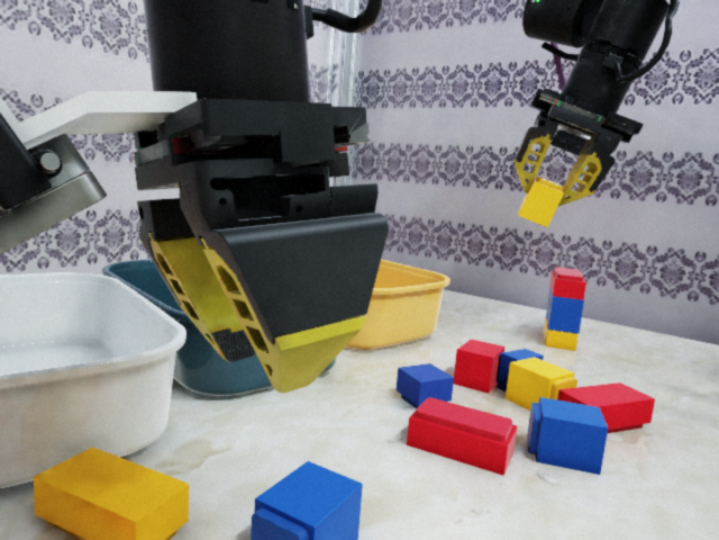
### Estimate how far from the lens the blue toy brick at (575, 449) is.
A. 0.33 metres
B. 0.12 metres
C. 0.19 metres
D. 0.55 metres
A.

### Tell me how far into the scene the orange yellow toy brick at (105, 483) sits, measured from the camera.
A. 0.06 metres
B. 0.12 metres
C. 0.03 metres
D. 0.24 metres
D.

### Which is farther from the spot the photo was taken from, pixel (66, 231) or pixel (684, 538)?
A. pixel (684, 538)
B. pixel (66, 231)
B.

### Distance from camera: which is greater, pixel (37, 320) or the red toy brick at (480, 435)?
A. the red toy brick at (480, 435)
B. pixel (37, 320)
B.

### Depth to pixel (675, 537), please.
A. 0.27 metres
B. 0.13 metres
A.

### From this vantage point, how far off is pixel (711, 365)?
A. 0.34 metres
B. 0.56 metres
B.

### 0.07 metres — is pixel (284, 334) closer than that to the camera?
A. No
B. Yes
A.

